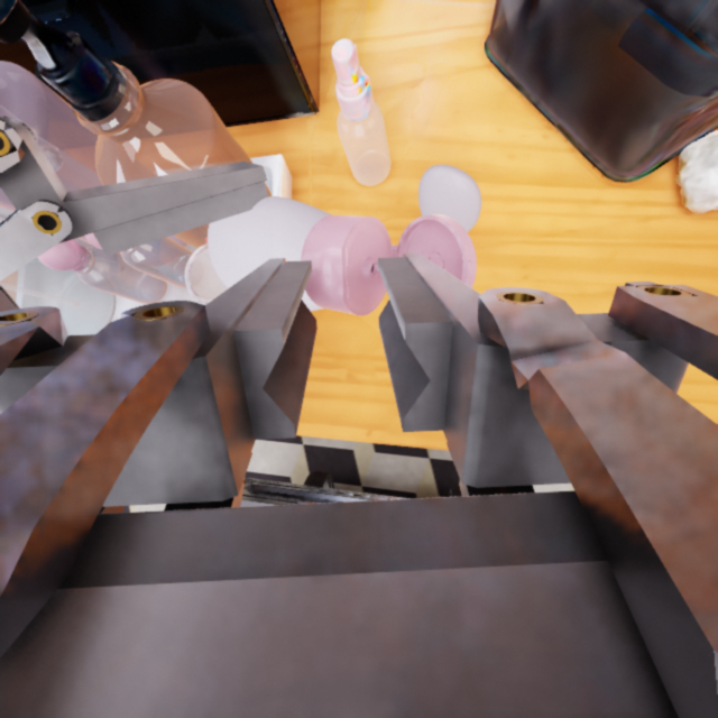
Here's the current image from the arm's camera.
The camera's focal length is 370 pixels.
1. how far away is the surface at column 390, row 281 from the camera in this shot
The surface at column 390, row 281 sits about 8 cm away.
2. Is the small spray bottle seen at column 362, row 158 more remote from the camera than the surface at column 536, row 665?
yes
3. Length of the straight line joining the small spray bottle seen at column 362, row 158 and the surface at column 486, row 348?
It comes to 27 cm.
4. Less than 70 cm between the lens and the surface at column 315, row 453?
no
